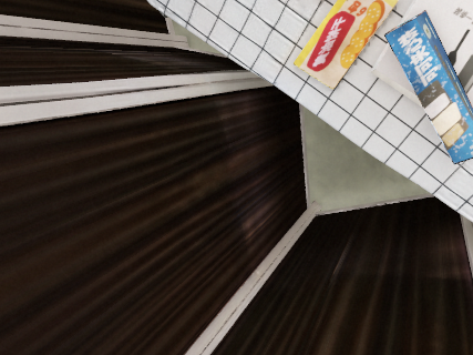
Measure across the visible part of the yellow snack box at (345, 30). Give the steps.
True span ≈ 7.7 cm
Edge pixels: (325, 16), (365, 45)
Apparent span = √((365 - 325)² + (45 - 16)²) = 49 px
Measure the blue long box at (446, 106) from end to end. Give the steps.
True span ≈ 20.4 cm
Edge pixels: (404, 22), (472, 158)
Apparent span = √((472 - 404)² + (158 - 22)²) = 152 px
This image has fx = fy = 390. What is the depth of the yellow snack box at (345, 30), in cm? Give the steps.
Distance from the camera = focal length × true span / apparent span = 390 × 7.7 / 49 = 61.3 cm
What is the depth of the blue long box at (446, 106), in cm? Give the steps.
Distance from the camera = focal length × true span / apparent span = 390 × 20.4 / 152 = 52.3 cm
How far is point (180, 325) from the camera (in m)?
0.703
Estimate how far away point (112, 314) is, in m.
0.547
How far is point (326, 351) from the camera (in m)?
0.660
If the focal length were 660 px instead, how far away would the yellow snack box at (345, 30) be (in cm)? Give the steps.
Distance from the camera = focal length × true span / apparent span = 660 × 7.7 / 49 = 103.7 cm
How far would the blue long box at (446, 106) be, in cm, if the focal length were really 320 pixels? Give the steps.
Distance from the camera = focal length × true span / apparent span = 320 × 20.4 / 152 = 42.9 cm
